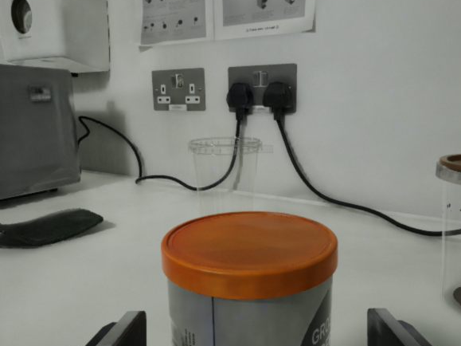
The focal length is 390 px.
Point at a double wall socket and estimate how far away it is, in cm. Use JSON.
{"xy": [180, 84], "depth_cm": 81.7}
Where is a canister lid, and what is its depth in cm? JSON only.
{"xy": [295, 266], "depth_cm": 13.8}
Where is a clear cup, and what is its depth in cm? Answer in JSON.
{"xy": [216, 180], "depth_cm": 51.0}
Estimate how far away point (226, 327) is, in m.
0.14
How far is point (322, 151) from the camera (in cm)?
68.5
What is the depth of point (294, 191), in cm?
72.9
